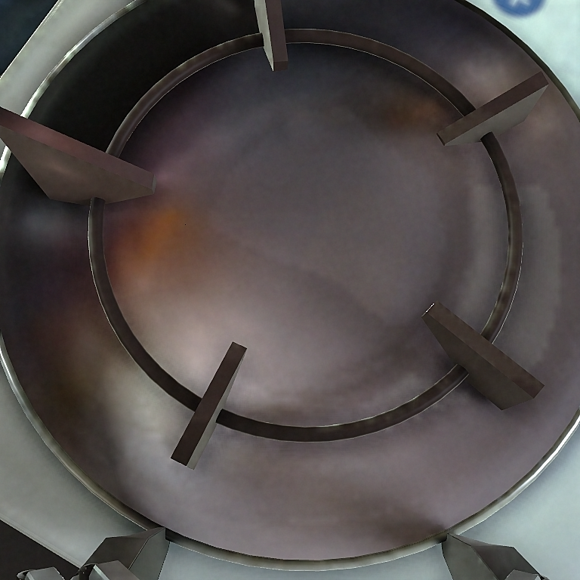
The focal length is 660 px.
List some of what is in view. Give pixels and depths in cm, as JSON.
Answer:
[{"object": "stove grate", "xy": [48, 155], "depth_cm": 19.3}]

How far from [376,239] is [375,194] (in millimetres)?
18

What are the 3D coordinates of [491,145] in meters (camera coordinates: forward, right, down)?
(0.231, 0.070, -0.051)

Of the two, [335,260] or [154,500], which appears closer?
[154,500]

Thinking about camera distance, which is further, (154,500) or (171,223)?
(171,223)

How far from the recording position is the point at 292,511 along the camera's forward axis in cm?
20.9

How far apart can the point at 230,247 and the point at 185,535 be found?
3.88 inches

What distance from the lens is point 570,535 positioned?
219mm

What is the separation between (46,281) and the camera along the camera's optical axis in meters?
0.23

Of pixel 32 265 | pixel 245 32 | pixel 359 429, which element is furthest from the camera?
pixel 245 32

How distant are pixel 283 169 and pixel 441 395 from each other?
100 mm

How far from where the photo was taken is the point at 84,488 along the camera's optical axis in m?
0.22

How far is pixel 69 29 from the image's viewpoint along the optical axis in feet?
0.86

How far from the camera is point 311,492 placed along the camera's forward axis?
212 millimetres

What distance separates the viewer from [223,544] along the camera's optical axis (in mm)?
208

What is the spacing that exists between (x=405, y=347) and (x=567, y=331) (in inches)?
2.16

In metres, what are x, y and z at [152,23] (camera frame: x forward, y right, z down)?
(0.250, -0.052, -0.101)

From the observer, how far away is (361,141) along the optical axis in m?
0.25
